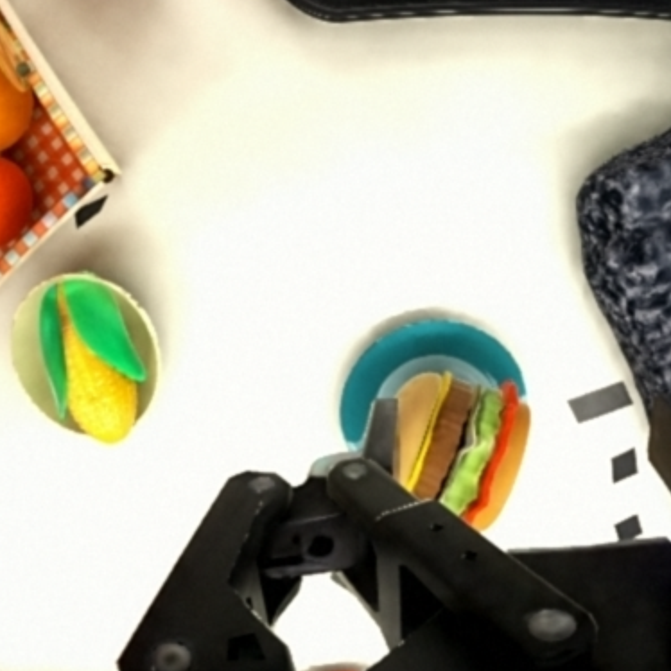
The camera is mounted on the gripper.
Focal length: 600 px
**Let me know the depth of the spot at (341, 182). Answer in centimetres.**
29 centimetres

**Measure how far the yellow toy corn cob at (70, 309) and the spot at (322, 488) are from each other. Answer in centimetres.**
19 centimetres

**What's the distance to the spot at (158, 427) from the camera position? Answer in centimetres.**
32 centimetres

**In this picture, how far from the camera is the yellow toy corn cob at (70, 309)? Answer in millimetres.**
262 millimetres

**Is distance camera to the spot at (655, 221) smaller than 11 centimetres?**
no

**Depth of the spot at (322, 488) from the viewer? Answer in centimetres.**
12 centimetres

